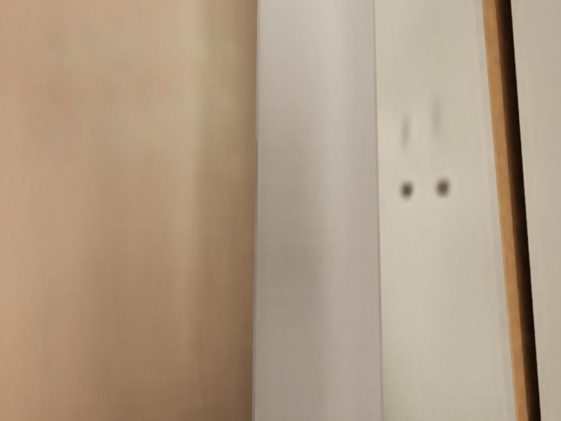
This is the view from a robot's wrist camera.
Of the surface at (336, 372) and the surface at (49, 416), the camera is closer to the surface at (336, 372).
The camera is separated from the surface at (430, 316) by 19.3 cm.
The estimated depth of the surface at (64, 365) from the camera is 19.2 cm.
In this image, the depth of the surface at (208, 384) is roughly 21.6 cm.
